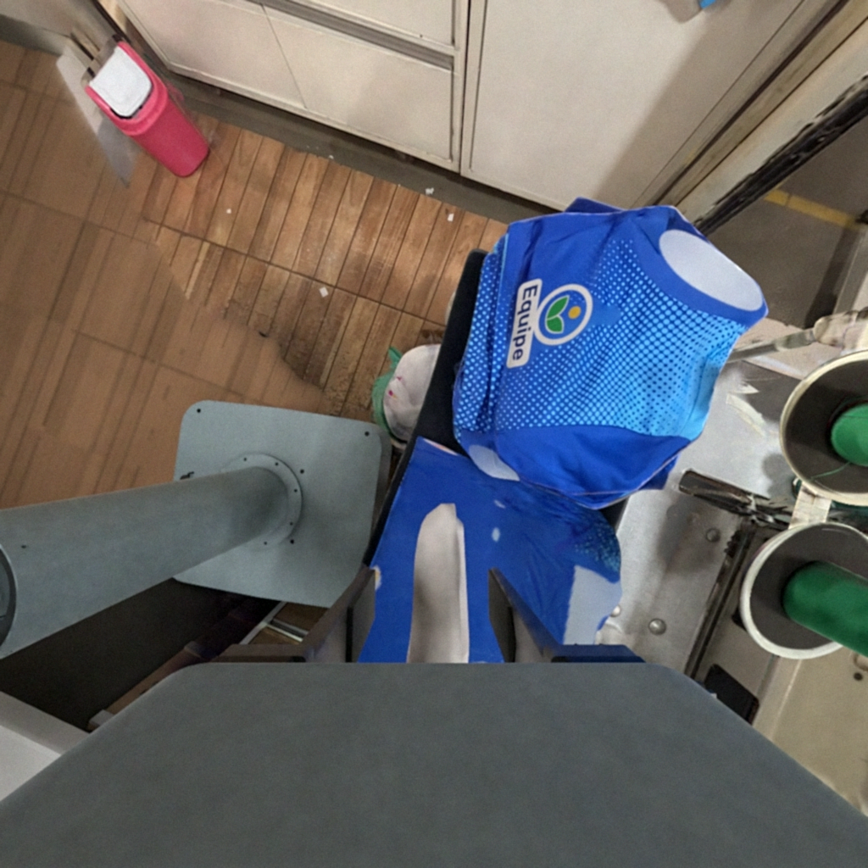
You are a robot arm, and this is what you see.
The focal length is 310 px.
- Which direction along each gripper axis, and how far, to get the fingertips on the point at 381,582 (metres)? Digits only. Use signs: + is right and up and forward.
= (-0.065, -0.068, 0.208)
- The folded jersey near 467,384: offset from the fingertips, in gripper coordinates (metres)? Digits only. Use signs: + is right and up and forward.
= (0.039, 0.167, 0.136)
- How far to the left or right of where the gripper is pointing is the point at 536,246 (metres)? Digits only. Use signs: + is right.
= 0.104
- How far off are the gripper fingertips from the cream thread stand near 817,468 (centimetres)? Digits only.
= 31.9
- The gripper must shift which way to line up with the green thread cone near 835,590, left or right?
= right
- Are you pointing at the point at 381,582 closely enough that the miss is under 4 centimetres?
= nope
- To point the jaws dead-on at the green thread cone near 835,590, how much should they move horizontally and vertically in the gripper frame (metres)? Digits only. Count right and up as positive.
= (0.285, -0.011)
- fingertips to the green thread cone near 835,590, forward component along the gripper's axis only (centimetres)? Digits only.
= 3.3
